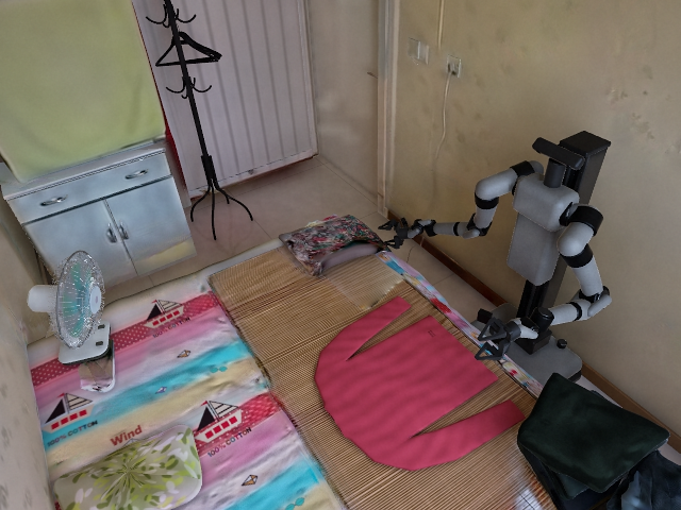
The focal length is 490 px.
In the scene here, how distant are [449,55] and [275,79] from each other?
1613mm

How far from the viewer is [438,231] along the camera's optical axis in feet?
7.263

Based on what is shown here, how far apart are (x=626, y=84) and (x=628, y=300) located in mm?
862

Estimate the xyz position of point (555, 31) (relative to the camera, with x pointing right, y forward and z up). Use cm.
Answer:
(80.3, 182.8, 83.5)

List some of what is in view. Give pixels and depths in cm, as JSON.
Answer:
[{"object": "bamboo mat", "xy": [302, 312], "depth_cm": 206.7}, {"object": "black metal coat stand", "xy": [209, 174], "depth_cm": 321.1}, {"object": "cabinet", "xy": [19, 189], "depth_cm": 242.7}, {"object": "dark floral cloth", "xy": [322, 254], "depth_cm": 226.5}, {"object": "dark green folded garment", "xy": [564, 410], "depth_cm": 145.6}, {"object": "pinkish-red garment", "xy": [402, 397], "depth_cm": 171.7}]

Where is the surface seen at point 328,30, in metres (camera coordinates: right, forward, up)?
(-0.083, 3.316, 1.522)

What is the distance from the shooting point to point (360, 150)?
357.7 cm

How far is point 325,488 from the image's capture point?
1496 mm

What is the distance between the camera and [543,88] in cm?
196.9

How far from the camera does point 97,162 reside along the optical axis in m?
2.605

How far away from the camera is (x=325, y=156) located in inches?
161.59

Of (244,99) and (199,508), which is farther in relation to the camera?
(244,99)

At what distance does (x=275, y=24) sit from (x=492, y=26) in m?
1.784

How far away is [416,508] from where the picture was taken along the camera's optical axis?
144.0 centimetres

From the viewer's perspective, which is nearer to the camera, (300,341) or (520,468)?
(520,468)

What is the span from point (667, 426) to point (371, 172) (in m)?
2.301

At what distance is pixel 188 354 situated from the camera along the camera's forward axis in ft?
6.296

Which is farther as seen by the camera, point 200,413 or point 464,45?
point 464,45
